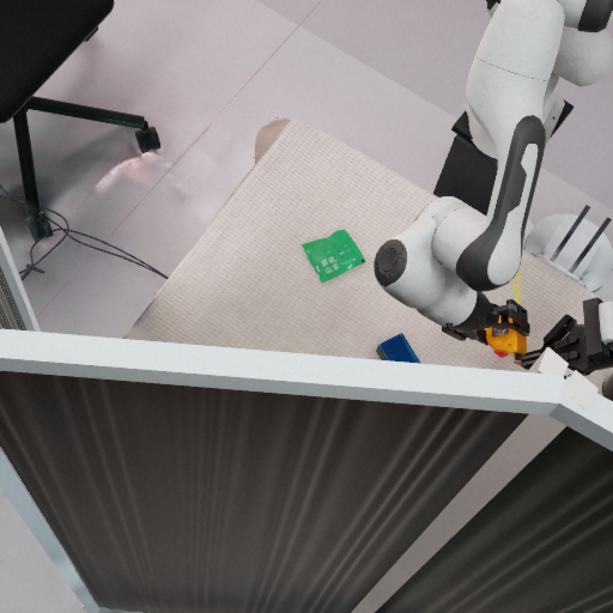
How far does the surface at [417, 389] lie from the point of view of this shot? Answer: About 0.86 m
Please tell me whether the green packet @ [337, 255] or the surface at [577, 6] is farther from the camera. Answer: The green packet @ [337, 255]
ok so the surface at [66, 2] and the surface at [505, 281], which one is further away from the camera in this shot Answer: The surface at [66, 2]
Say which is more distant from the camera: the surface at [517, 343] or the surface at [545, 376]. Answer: The surface at [517, 343]
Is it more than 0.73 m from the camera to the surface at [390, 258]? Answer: Yes
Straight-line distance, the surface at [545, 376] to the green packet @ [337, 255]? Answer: About 1.21 m
